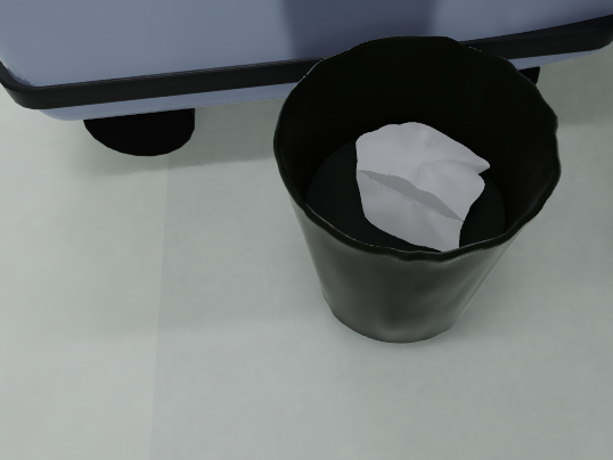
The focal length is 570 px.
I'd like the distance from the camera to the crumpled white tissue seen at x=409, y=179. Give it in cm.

54.6

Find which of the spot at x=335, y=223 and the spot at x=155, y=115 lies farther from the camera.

spot at x=155, y=115

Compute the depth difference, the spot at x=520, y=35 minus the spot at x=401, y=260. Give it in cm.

19.0

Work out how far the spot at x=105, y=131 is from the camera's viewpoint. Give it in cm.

78.6

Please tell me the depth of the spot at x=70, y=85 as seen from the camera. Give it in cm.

63.8

